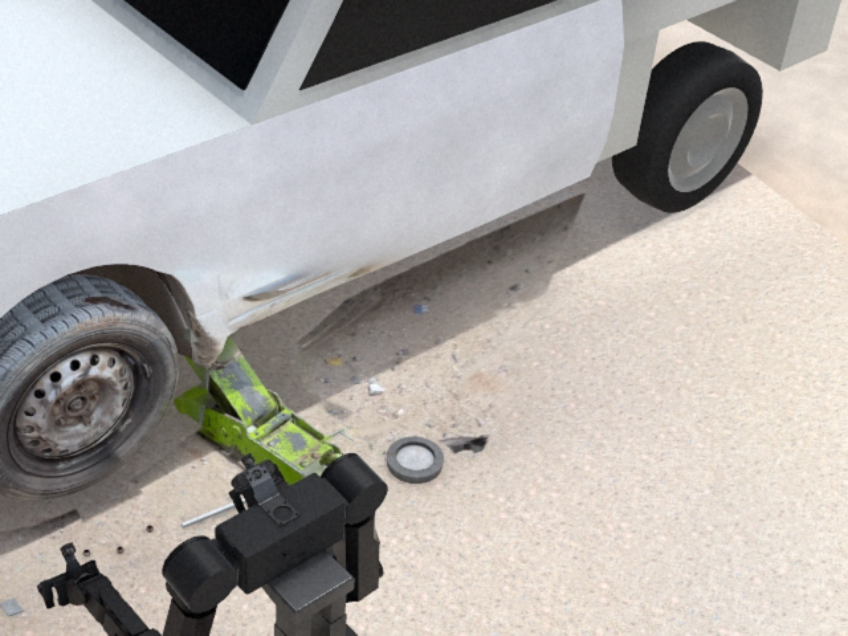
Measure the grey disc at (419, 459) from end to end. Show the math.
True size ≈ 17.8 cm
Edges: (386, 459), (443, 459)
Size in the image = 443 − 386 = 57 px
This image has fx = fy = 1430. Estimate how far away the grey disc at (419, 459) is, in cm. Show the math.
Depth = focal length × true size ÷ size in the image = 1430 × 17.8 ÷ 57 = 446.6 cm
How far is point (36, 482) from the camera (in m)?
3.981
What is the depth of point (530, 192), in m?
4.847
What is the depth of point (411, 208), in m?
4.408
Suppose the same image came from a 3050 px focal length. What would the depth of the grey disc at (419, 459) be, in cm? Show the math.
Depth = focal length × true size ÷ size in the image = 3050 × 17.8 ÷ 57 = 952.5 cm
